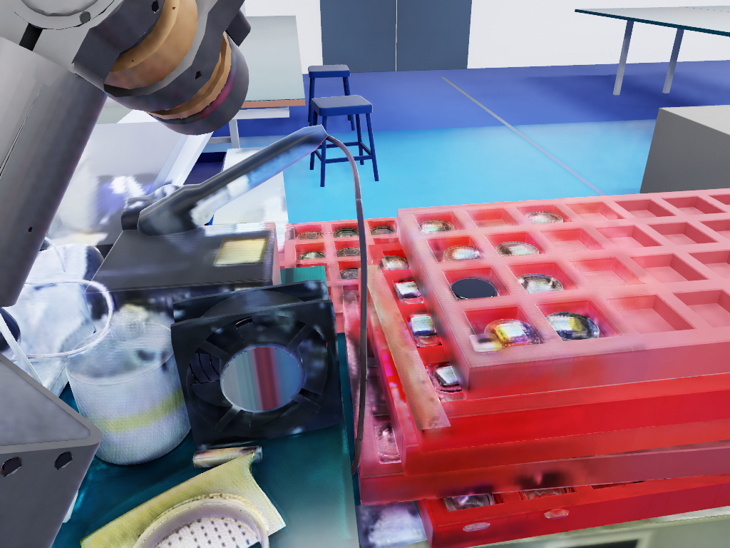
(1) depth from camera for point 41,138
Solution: 17.2 cm.
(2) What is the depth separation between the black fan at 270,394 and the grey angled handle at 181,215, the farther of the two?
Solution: 9.8 cm.
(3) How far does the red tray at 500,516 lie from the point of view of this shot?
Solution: 50.1 cm.
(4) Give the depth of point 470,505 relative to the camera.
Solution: 51.6 cm.
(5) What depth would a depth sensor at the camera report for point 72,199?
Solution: 68.0 cm.
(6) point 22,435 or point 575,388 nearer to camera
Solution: Point 22,435.
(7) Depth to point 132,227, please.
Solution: 56.1 cm.
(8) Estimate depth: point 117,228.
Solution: 60.2 cm.
